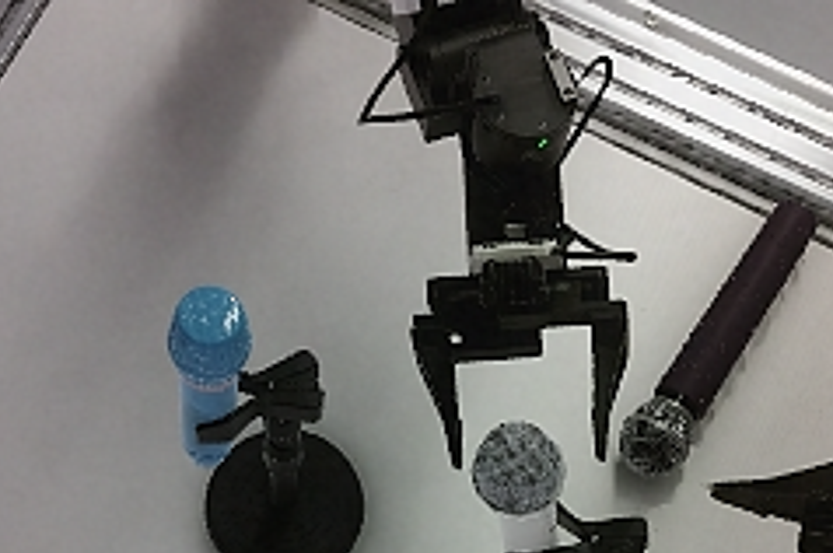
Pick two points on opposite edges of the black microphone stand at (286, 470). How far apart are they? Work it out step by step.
Real size ≈ 10.3 cm
Edge pixels: (203, 501), (342, 451)
Size in pixels = √((342 − 203)² + (501 − 451)²) = 148 px
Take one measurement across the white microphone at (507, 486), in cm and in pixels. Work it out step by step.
Real size ≈ 4.8 cm
Edge pixels: (472, 486), (562, 486)
Size in pixels = 562 − 472 = 90 px
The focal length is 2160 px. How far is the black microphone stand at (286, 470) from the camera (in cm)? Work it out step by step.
Distance = focal length × real size ÷ size in pixels = 2160 × 10.3 ÷ 148 = 150.3 cm
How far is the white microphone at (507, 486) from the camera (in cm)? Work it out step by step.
Distance = focal length × real size ÷ size in pixels = 2160 × 4.8 ÷ 90 = 115.2 cm
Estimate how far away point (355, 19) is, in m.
1.657
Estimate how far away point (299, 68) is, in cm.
162.0
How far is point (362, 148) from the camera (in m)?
1.605
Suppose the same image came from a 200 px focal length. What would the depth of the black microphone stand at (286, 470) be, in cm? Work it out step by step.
Distance = focal length × real size ÷ size in pixels = 200 × 10.3 ÷ 148 = 13.9 cm
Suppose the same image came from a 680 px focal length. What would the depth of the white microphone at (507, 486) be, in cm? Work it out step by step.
Distance = focal length × real size ÷ size in pixels = 680 × 4.8 ÷ 90 = 36.3 cm
